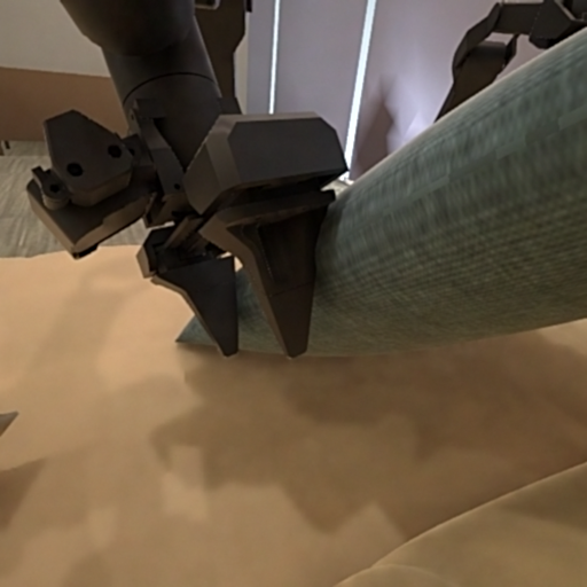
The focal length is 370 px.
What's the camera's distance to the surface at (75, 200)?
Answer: 15.9 cm
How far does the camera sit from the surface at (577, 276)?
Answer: 9.7 cm
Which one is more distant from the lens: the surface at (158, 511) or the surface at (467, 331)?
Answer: the surface at (158, 511)
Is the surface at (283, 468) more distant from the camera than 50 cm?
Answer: no
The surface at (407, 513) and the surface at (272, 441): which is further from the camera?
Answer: the surface at (272, 441)
